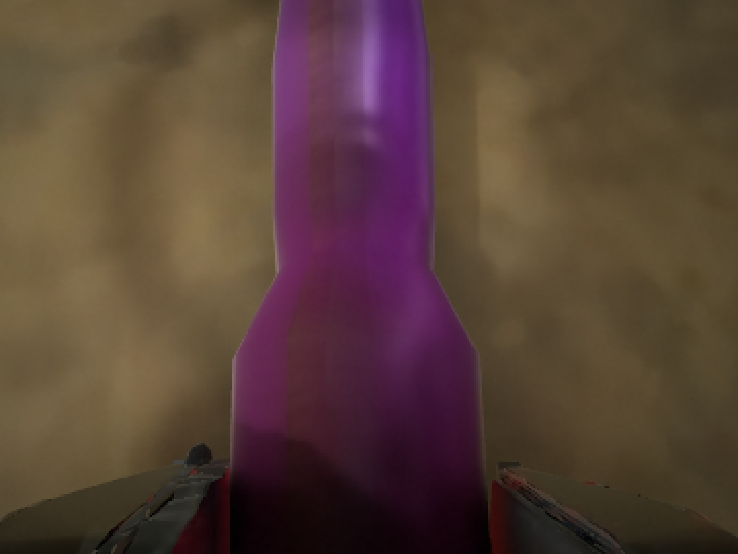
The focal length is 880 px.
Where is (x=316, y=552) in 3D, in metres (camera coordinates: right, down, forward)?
(-0.003, 0.018, 0.057)

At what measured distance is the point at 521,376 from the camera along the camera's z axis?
0.091m

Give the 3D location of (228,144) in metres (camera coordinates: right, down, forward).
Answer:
(-0.016, -0.015, 0.097)

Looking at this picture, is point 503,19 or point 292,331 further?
point 503,19

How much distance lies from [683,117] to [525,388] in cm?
3.7

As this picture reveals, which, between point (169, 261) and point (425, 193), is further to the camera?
point (169, 261)

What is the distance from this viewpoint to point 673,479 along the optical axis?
8.8 cm

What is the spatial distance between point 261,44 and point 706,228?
0.177 feet

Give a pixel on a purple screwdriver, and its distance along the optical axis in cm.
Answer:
[337, 337], 6.1 cm

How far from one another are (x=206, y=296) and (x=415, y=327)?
0.036 metres

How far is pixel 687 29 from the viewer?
10.5 cm

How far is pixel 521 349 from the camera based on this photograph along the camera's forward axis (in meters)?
0.092

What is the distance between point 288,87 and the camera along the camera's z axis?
7.3 centimetres

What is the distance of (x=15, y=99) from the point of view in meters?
0.098

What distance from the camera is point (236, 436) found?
64 millimetres

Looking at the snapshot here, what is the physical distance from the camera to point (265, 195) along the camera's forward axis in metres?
0.096
